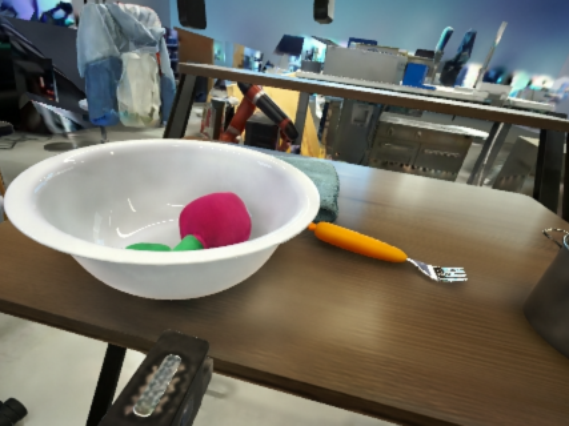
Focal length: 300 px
Question: Which of the spot at (523, 179) and the fork at pixel (383, 252) is at the front, depth-wise?
Answer: The fork at pixel (383, 252).

Question: 90 mm — is the spot at (440, 384) closer than that to the camera? Answer yes or no.
Answer: No.

Question: So how far away from us is the spot at (489, 201) in this picture?
Answer: 482 mm.

Question: Is the spot at (265, 139) nearer the camera than the spot at (255, 274), or is it the reverse?
Answer: The spot at (255, 274).

Question: Measure how far the fork at pixel (383, 252) and the white bowl at pixel (101, 196) are from each other.
Answer: 257 mm.

Question: What's the z-distance of the white bowl at pixel (101, 196) from the camera?
Answer: 251 mm.

Question: What distance separates the spot at (452, 402) from the camera?
Answer: 174 mm.

